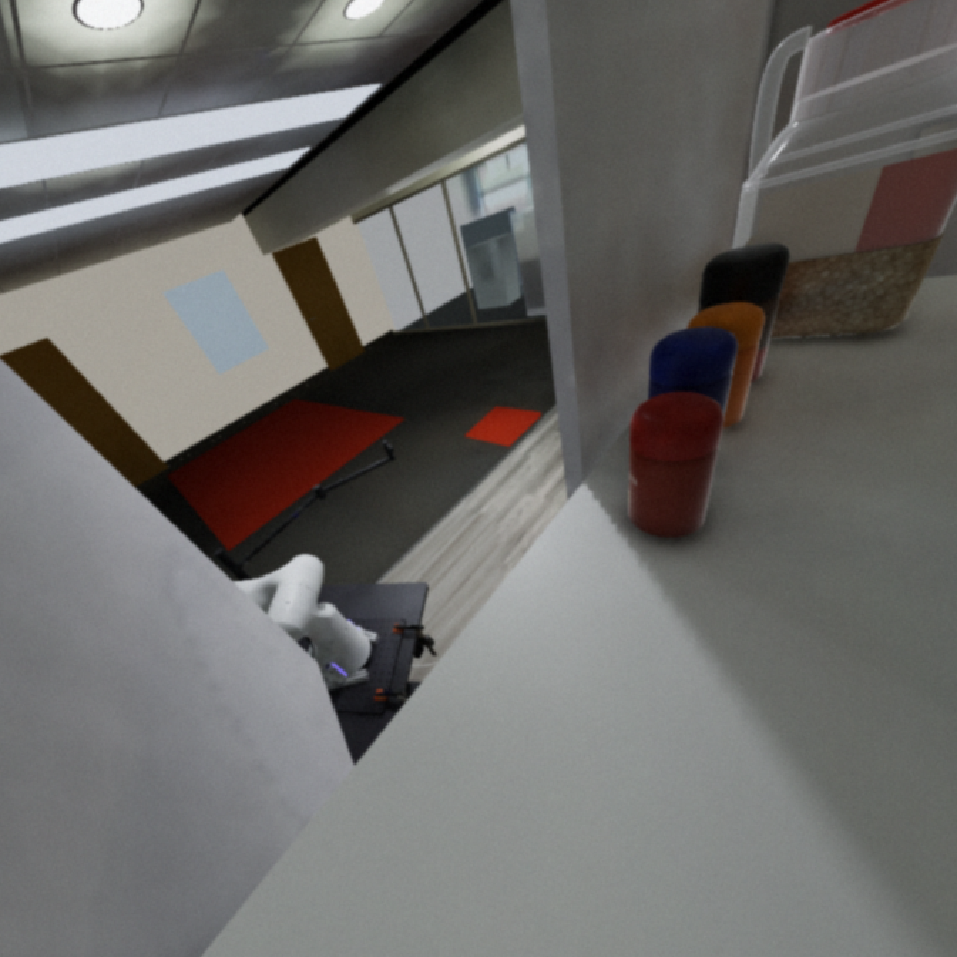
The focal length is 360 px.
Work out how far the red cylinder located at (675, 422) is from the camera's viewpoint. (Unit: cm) 18.3cm
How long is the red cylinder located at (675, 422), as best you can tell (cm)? 8.7cm
